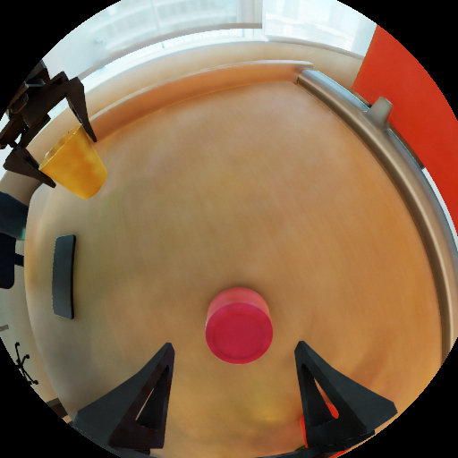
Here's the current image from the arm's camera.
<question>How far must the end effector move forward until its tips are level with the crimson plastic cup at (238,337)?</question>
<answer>19 mm</answer>
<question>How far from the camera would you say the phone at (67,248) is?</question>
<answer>225 mm</answer>
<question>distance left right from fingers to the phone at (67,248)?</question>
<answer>left by 305 mm</answer>
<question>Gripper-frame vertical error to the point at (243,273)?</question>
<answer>down by 18 mm</answer>
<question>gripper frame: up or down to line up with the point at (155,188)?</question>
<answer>up</answer>
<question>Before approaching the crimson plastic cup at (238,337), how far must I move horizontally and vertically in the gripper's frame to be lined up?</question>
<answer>right by 3 mm / down by 11 mm</answer>
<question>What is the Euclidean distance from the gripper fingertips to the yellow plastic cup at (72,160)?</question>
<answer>234 mm</answer>
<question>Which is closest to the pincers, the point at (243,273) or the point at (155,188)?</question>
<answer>the point at (243,273)</answer>
